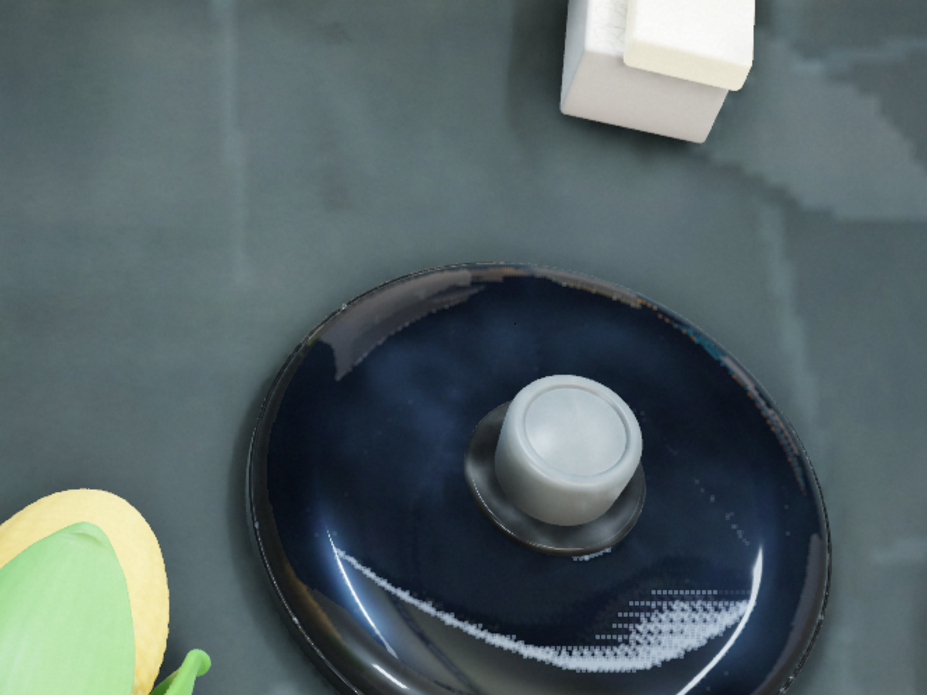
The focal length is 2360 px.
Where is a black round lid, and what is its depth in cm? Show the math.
Pixel: (494, 551)
Endpoints: (268, 390), (806, 659)
Size in the image = sqrt((806 - 268)**2 + (659 - 390)**2) = 602 px
Real size ~ 11.2 cm
Depth = focal length * real size / size in the image = 2360 * 11.2 / 602 = 43.9 cm
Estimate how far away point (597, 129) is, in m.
0.514
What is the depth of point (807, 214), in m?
0.513
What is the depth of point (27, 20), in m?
0.498
